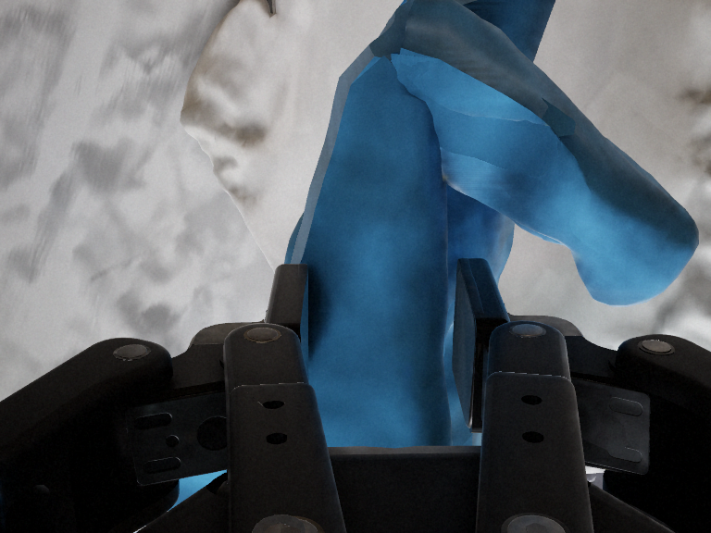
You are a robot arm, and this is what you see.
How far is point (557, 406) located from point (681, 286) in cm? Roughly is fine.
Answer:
About 32 cm.
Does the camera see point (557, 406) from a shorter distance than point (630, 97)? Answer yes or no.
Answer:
Yes.
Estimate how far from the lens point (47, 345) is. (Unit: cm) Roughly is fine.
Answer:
About 67 cm.
